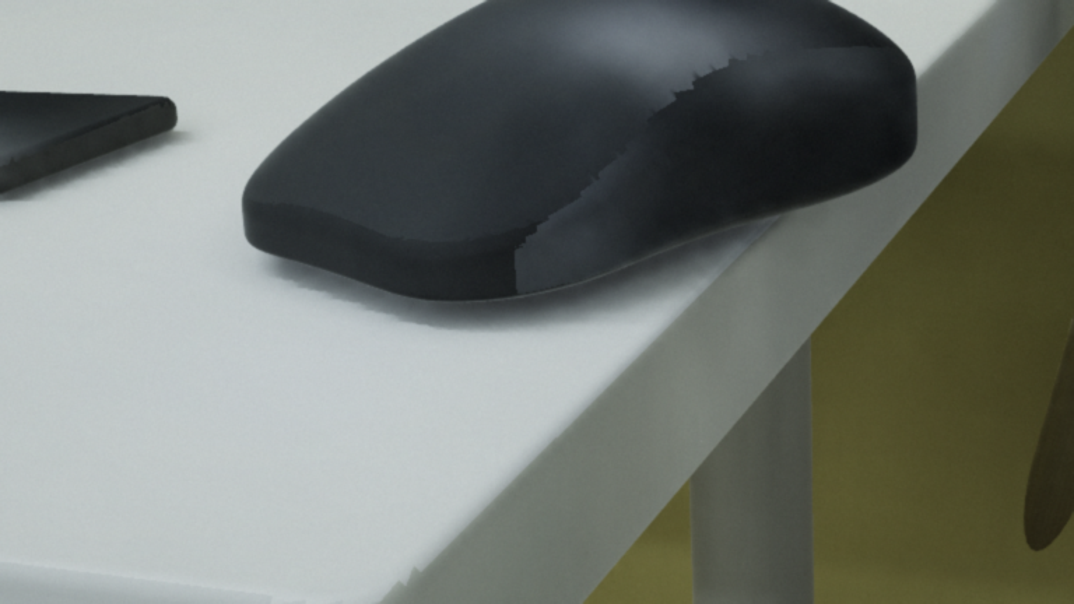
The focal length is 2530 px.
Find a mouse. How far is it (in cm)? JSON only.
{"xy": [557, 123], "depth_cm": 34.3}
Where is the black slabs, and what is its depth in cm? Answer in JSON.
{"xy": [51, 125], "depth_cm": 43.0}
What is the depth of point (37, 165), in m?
0.41
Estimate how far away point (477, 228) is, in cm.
33.4
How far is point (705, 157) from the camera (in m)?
0.35
